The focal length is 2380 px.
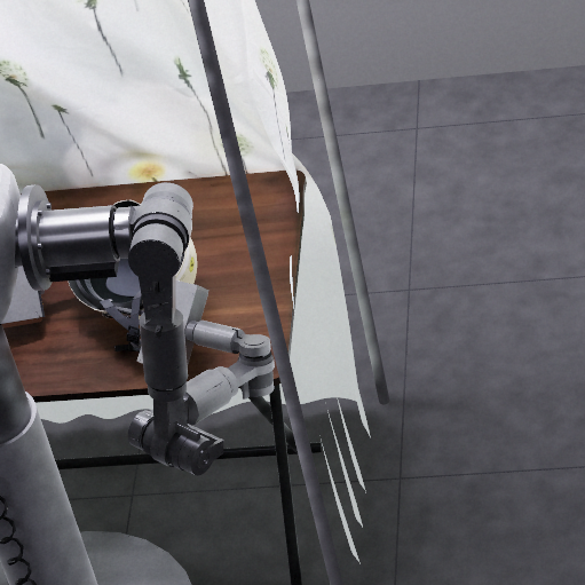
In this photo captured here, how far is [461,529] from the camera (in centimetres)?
505.2

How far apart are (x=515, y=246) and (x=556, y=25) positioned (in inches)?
27.49

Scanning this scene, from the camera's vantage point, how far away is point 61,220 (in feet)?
12.826

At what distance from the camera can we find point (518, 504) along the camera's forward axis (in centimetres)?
507.7

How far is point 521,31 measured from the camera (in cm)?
607.1

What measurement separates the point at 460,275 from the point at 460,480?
654mm

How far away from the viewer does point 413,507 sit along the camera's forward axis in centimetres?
512.0

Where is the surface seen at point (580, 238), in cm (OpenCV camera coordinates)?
(68.5, -12.8, 565.3)

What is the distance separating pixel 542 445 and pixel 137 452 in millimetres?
914

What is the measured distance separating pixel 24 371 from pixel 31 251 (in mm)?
697

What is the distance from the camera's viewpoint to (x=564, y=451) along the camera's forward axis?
203.33 inches

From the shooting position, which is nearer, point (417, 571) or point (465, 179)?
point (417, 571)

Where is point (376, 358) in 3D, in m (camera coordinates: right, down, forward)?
(0.185, 0.147, 5.263)

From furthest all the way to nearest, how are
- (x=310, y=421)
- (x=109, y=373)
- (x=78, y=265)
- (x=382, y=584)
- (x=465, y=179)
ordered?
(x=465, y=179) > (x=310, y=421) > (x=382, y=584) > (x=109, y=373) > (x=78, y=265)

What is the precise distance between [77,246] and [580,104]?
7.911 feet

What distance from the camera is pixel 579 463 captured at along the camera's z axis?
5133 mm

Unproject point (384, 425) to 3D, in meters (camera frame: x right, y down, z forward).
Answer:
(0.204, 0.296, 5.314)

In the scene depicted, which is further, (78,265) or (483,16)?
(483,16)

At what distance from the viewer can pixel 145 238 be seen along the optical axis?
382.7 centimetres

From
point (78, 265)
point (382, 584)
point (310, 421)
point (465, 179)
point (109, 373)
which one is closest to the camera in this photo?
point (78, 265)

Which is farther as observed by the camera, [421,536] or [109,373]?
[421,536]

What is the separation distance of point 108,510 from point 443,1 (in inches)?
64.43

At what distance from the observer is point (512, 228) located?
225.22 inches
